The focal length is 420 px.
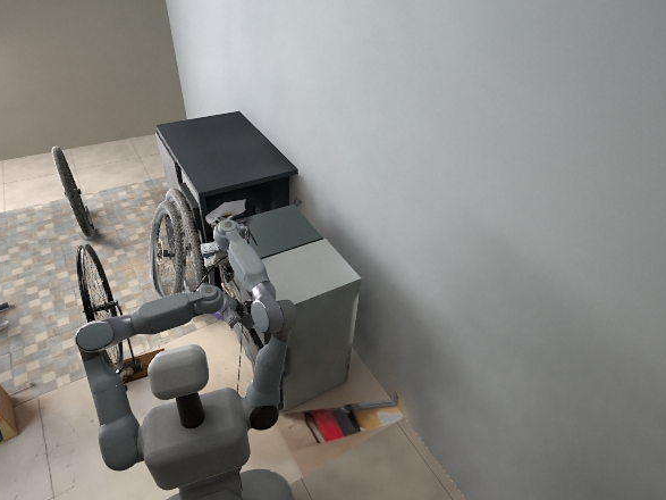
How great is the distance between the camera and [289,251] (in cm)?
190.4

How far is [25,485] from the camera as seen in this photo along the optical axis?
71.84 inches

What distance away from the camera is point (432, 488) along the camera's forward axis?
1909 millimetres

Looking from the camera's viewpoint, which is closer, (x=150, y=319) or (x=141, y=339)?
(x=150, y=319)

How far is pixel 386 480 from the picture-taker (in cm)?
192.4

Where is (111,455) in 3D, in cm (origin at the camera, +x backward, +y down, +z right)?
(-119.7, 58.7, -63.6)

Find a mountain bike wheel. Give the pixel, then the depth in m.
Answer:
(179,269), 2.291 m

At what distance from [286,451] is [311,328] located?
656 mm

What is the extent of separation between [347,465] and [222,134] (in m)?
2.033

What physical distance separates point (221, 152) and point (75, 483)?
1795mm

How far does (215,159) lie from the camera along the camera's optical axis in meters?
2.425

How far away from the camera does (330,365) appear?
82.85 inches

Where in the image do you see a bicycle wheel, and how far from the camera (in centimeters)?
(91, 310), 173.5 centimeters

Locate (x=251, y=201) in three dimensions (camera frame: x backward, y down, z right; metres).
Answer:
(-2.384, -0.274, -0.466)

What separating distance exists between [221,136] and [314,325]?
4.804 ft

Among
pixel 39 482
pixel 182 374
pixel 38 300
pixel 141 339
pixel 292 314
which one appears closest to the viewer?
pixel 182 374

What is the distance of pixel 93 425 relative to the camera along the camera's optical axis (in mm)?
2043

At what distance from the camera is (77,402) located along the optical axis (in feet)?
6.980

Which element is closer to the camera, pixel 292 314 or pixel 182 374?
pixel 182 374
